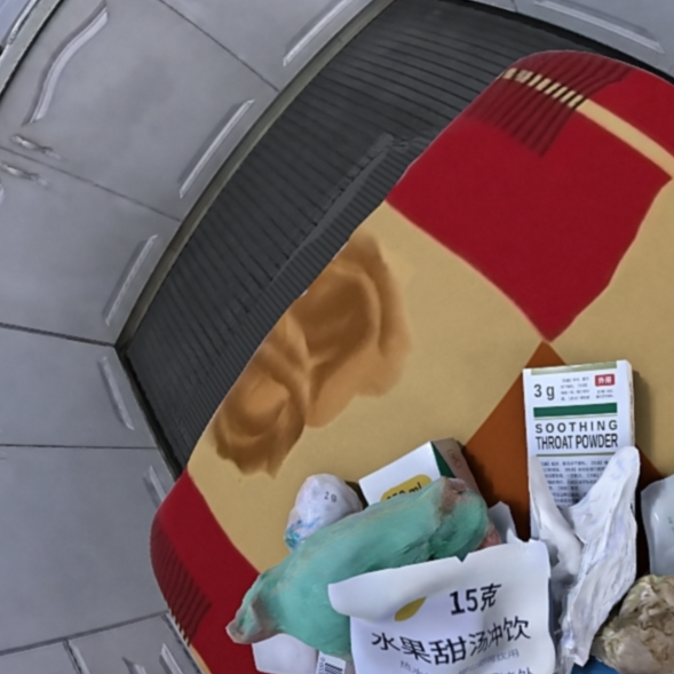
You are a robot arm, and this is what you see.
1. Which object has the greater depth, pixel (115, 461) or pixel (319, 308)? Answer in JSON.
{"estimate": "pixel (115, 461)"}
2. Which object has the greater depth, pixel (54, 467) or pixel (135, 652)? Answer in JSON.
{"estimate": "pixel (54, 467)"}
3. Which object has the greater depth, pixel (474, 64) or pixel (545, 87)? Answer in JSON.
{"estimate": "pixel (474, 64)"}
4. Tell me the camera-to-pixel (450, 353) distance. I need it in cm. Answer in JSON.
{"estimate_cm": 26.4}
